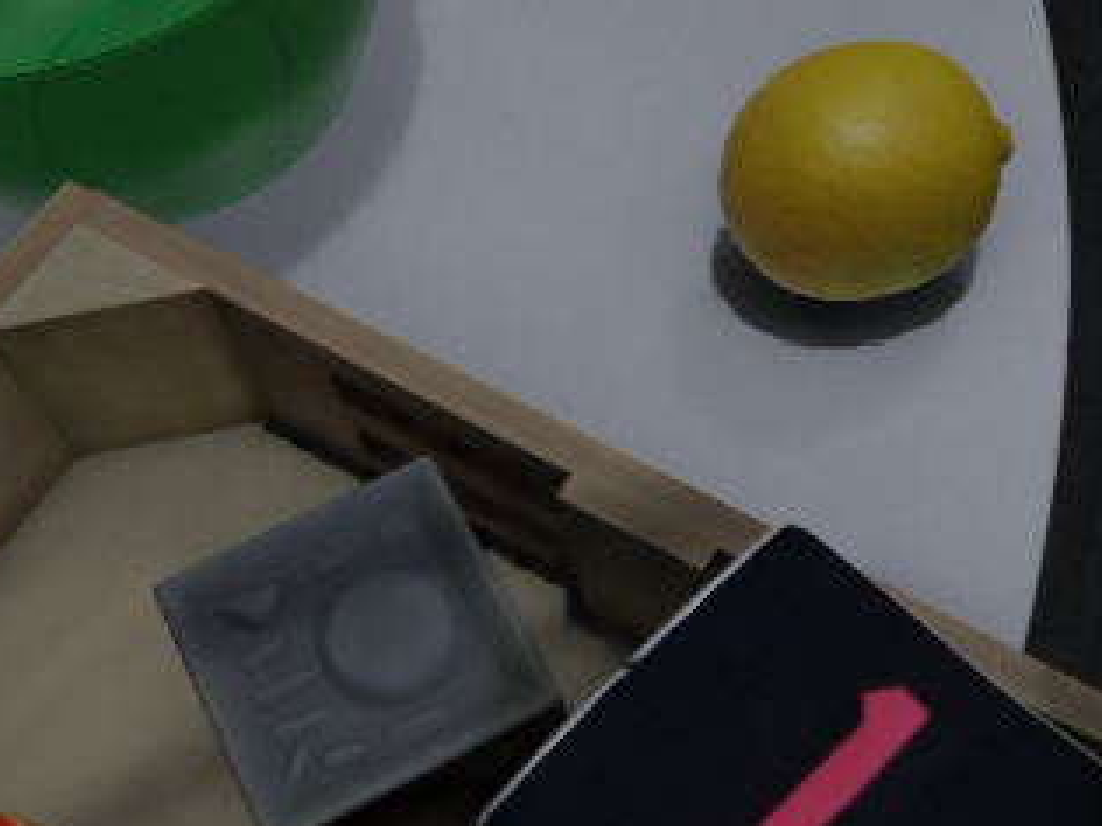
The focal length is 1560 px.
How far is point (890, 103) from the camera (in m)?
0.315
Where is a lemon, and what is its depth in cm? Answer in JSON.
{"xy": [806, 194], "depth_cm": 31.8}
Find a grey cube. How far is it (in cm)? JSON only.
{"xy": [313, 673], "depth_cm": 26.6}
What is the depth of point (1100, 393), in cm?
120.4
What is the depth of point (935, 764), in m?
0.225
